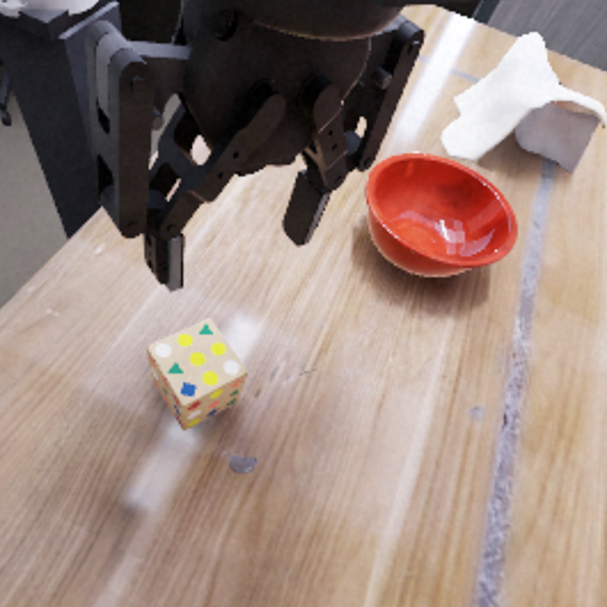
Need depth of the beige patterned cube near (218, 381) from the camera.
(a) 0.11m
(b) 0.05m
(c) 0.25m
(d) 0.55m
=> c
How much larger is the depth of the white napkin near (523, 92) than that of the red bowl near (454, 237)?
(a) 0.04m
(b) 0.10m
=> b
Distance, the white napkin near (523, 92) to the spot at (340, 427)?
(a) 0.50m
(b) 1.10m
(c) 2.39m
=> a
